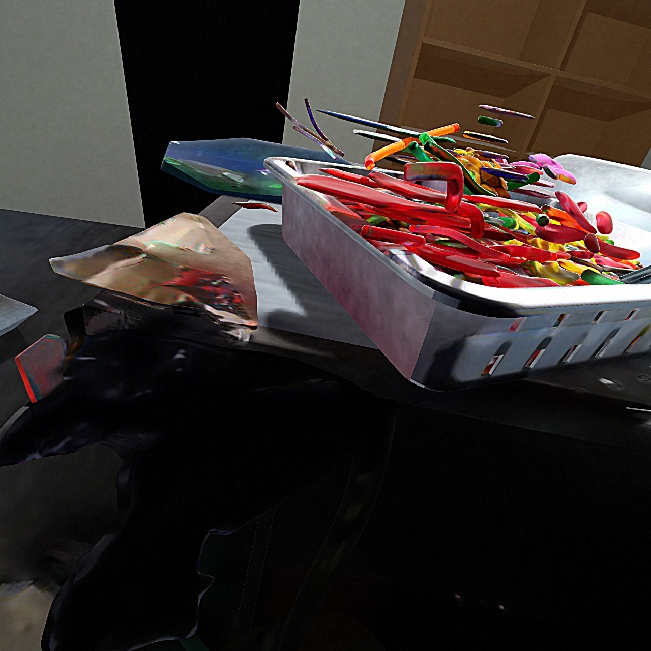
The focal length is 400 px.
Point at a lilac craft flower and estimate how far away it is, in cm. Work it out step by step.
Pixel: (555, 172)
Edge pixels: (536, 154), (571, 184)
Span in pixels = sqrt((571 - 536)^2 + (184 - 154)^2) = 46 px
True span: about 3.7 cm
Distance = focal length * true span / span in pixels = 400 * 3.7 / 46 = 32.2 cm
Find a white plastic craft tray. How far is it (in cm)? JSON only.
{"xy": [435, 305], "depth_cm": 20.2}
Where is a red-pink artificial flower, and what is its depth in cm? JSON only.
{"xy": [569, 207], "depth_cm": 24.2}
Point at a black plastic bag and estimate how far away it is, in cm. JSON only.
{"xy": [220, 406], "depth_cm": 25.1}
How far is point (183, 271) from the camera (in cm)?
29.6
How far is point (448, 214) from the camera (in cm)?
22.8
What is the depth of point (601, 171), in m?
0.553
